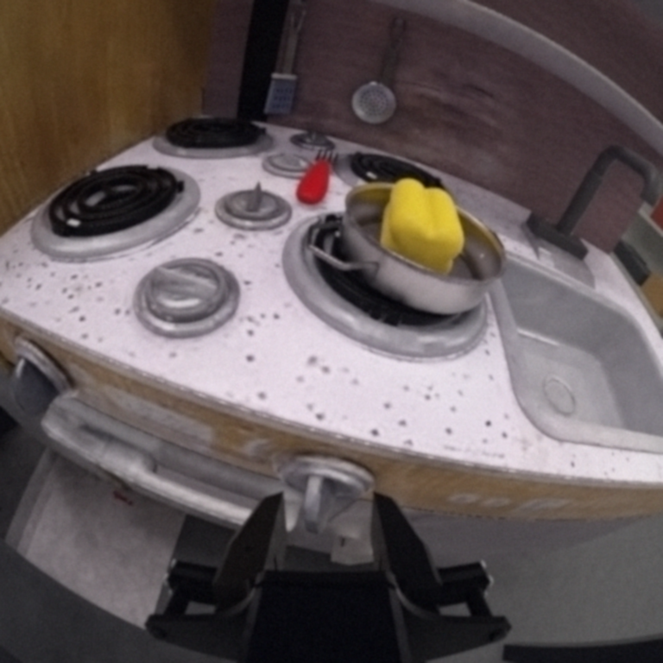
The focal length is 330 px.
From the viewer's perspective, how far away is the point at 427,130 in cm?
35.5

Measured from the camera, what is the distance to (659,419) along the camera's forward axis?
20.2 cm

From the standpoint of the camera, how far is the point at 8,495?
0.38 metres

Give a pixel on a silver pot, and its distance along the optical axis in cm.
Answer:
[413,291], 15.7 cm

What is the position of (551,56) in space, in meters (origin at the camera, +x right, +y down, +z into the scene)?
(0.207, -0.259, 0.189)

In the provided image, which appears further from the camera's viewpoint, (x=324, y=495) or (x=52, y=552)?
(x=52, y=552)

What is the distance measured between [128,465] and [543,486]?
0.927 ft

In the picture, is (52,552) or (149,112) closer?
(149,112)

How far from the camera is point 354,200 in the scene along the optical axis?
0.19 metres

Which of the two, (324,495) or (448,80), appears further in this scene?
(448,80)

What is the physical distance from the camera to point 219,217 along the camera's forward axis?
202 mm

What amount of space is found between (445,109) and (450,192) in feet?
0.41

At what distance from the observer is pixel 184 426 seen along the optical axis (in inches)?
6.42

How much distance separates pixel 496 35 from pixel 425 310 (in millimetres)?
318

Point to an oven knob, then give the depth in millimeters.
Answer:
(328,470), 145 millimeters

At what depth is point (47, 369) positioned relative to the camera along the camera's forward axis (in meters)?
0.14

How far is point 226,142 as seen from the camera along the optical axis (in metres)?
0.28

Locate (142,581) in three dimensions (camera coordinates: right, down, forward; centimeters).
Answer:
(-31.7, 41.9, 38.5)

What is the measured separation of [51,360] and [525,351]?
1.240ft
